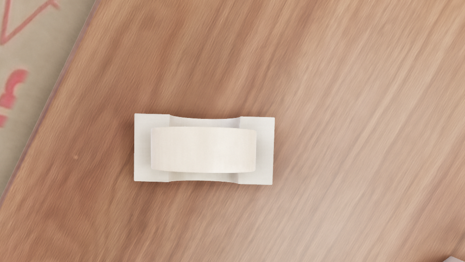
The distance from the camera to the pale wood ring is 11.2cm.
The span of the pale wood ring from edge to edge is 1.5cm.
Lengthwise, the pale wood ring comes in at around 3.8cm.
